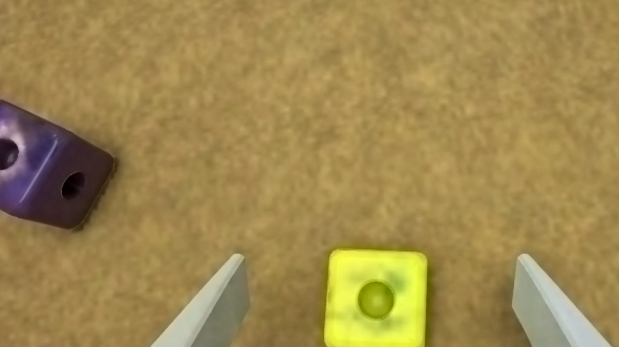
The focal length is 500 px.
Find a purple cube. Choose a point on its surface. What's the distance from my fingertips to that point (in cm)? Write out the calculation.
Where the fingertips would meet: pixel (381, 279), depth ≈ 15.1 cm
Purple cube: pixel (37, 183), depth ≈ 17.5 cm
Forward = object depth − fingertip depth = 17.5 − 15.1 = 2.4 cm
Right of the fingertips ≈ -12.0 cm
Down from the fingertips ≈ -3.0 cm
Total distance = √(forward² + right² + down²) = √(2.4² + (-12.0)² + (-3.0)²) = 12.6 cm
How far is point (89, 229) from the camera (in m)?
0.207
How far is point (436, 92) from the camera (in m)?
0.215
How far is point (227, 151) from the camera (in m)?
0.212
